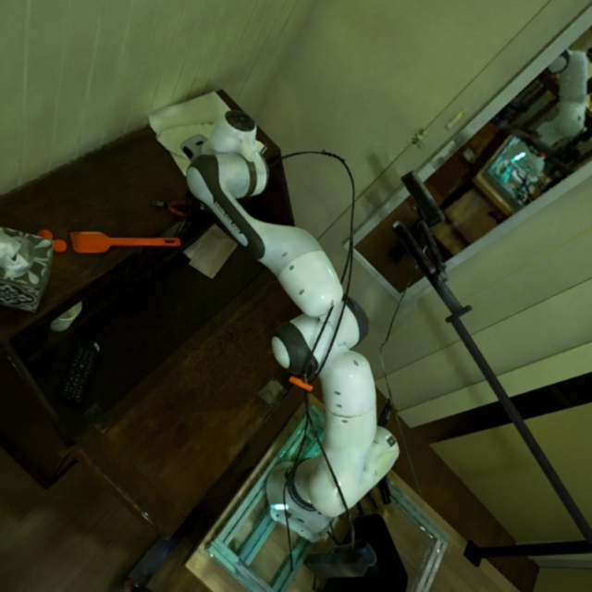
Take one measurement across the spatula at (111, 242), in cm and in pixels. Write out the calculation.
Physical span ≈ 25.8 cm
Opposite edges: (72, 242), (180, 242)
Span in the image = 180 - 72 = 108 px
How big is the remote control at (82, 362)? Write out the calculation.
Physical span ≈ 16.1 cm
Opposite edges: (68, 400), (90, 341)
Span in the image = √((90 - 68)² + (400 - 341)²) = 63 px
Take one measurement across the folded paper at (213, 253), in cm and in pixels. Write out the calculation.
Physical span ≈ 11.5 cm
Opposite edges: (197, 239), (223, 263)
Span in the image = √((223 - 197)² + (263 - 239)²) = 35 px
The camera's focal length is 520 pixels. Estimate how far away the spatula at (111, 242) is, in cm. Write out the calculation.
Depth = focal length × physical span / span in the image = 520 × 25.8 / 108 = 124.2 cm
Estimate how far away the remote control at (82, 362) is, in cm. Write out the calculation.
Depth = focal length × physical span / span in the image = 520 × 16.1 / 63 = 132.9 cm
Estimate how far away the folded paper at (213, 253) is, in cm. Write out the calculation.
Depth = focal length × physical span / span in the image = 520 × 11.5 / 35 = 170.9 cm
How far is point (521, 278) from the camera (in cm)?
189.2
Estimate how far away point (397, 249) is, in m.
2.137
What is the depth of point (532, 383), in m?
2.105
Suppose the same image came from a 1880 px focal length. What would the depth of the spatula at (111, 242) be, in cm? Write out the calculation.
Depth = focal length × physical span / span in the image = 1880 × 25.8 / 108 = 449.1 cm
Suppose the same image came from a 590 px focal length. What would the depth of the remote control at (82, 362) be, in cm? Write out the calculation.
Depth = focal length × physical span / span in the image = 590 × 16.1 / 63 = 150.8 cm
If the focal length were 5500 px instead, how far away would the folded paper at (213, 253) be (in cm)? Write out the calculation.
Depth = focal length × physical span / span in the image = 5500 × 11.5 / 35 = 1807.1 cm
